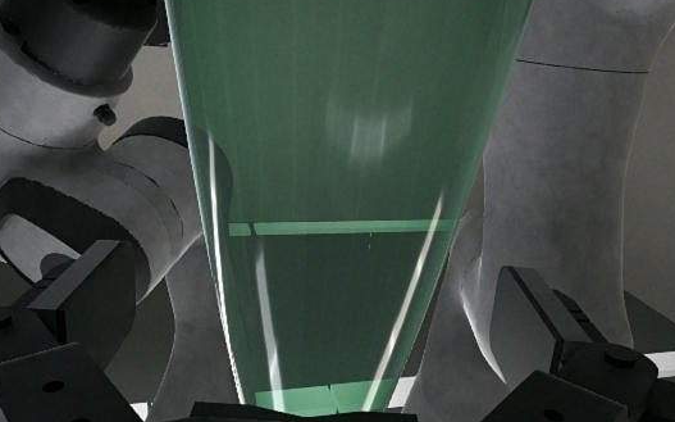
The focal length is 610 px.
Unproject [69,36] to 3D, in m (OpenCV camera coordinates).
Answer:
(-0.143, -0.093, 0.328)

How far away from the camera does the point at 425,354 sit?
1.868 ft

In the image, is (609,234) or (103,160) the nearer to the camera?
(103,160)

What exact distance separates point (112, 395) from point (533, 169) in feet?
1.36

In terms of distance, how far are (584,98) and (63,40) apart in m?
0.33

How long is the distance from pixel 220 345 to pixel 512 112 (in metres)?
0.31

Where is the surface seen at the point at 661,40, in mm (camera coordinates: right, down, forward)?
(229, -120, 432)

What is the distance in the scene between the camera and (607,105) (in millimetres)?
428

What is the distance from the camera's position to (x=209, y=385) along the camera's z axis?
1.687 feet

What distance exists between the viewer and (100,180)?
0.40 metres

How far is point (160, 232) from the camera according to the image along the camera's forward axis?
406mm

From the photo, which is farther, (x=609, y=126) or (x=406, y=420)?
(x=609, y=126)

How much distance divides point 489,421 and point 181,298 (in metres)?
0.49

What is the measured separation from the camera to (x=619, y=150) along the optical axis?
44.4cm

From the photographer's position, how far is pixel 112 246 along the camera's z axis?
133mm

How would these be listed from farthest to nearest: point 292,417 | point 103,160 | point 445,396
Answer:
point 445,396, point 103,160, point 292,417

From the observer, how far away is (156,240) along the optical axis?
0.40 m

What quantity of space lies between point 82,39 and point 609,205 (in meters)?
0.37

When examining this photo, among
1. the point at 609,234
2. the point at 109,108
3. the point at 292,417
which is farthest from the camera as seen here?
the point at 609,234

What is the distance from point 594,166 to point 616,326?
0.11 metres

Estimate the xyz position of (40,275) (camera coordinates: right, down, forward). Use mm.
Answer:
(-189, 41, 389)

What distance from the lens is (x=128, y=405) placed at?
72 mm

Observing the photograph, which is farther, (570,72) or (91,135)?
(570,72)
